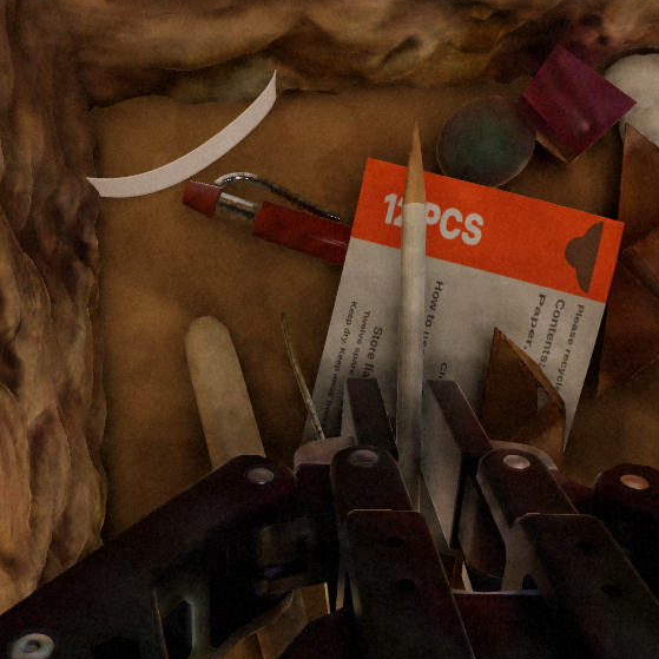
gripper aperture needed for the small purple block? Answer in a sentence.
The real width of the small purple block is roughly 2.1 cm.
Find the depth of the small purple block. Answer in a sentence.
The small purple block has a depth from the camera of 16.7 cm.
